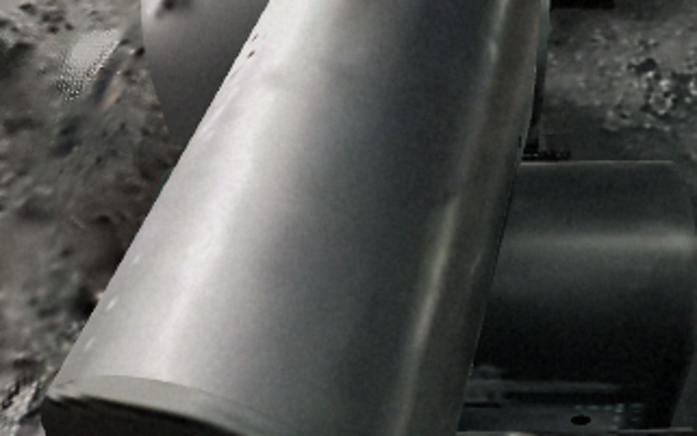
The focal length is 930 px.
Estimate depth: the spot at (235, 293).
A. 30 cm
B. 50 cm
A.
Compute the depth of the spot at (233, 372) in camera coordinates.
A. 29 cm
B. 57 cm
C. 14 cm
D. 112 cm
A.
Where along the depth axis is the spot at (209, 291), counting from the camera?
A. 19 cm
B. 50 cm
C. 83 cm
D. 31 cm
D.
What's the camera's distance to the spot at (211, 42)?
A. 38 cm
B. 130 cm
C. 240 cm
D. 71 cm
D.
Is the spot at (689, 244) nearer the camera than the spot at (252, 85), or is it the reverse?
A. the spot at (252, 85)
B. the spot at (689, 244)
A.
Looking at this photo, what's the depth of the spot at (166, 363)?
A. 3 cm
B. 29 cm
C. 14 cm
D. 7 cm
B.
